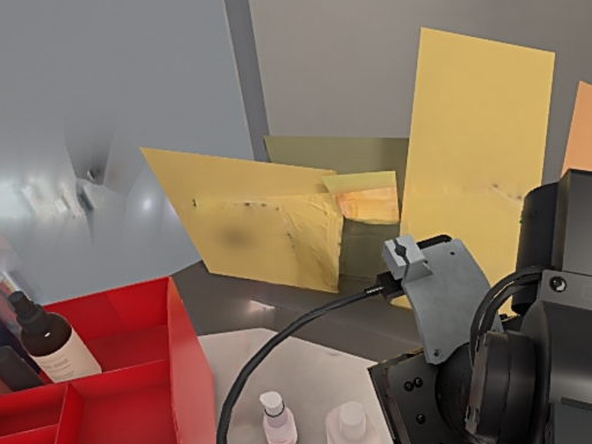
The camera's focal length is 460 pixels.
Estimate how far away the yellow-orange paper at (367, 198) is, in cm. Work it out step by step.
Actual size ≈ 11.2 cm
Edge pixels: (335, 201), (397, 197)
Size in pixels = sqrt((397 - 335)^2 + (201 - 197)^2) = 62 px
Depth = focal length * actual size / size in pixels = 460 * 11.2 / 62 = 83.1 cm
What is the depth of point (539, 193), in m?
0.22
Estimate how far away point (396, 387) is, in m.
0.27
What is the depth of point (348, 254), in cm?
93.9
